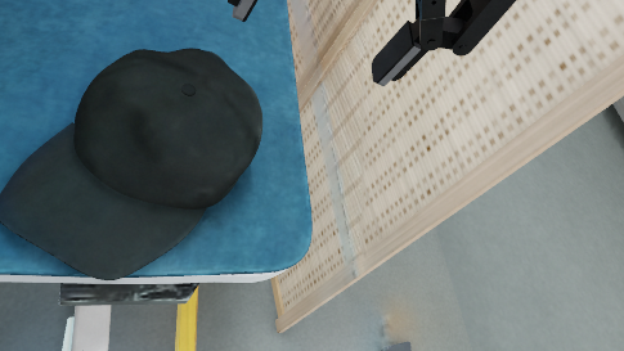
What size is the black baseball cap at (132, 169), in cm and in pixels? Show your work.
True span ≈ 24.8 cm
Endpoints: (57, 258), (224, 61)
Span in the image = √((224 - 57)² + (258 - 61)²) = 258 px
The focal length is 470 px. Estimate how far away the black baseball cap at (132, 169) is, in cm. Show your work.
Distance from the camera = focal length · true span / span in the image = 470 · 24.8 / 258 = 45.2 cm
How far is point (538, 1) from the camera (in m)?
0.615
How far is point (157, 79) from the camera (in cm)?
46.7
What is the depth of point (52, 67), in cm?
52.0
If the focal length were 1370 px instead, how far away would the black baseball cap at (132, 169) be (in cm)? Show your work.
Distance from the camera = focal length · true span / span in the image = 1370 · 24.8 / 258 = 131.7 cm
